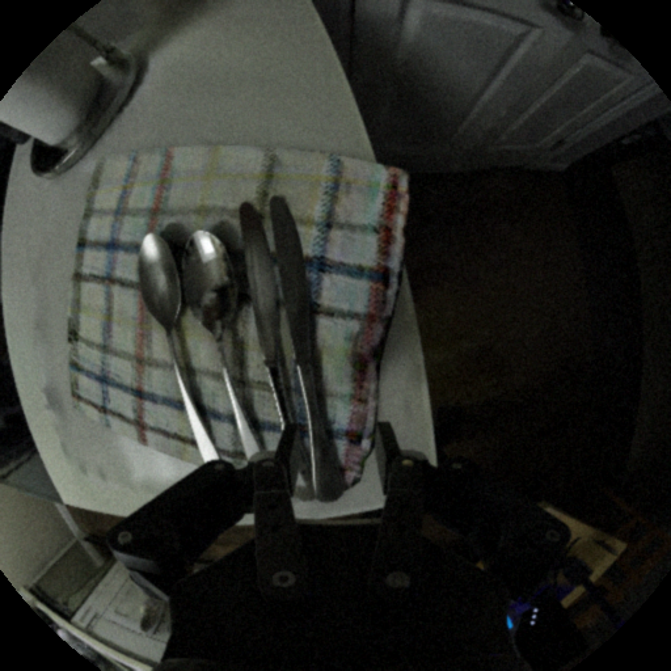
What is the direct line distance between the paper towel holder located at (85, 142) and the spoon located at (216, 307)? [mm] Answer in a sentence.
It comes to 240 mm.
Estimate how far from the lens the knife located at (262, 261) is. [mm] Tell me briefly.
174 mm from the camera.
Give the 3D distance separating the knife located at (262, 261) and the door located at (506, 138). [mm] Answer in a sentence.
The distance is about 1054 mm.
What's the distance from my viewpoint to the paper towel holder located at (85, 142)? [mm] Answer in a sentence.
I'd estimate 150 mm.
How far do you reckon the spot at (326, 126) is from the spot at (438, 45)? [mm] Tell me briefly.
Roughly 500 mm in a straight line.
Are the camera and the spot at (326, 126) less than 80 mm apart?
no
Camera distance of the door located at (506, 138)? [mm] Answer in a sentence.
It's about 692 mm away.
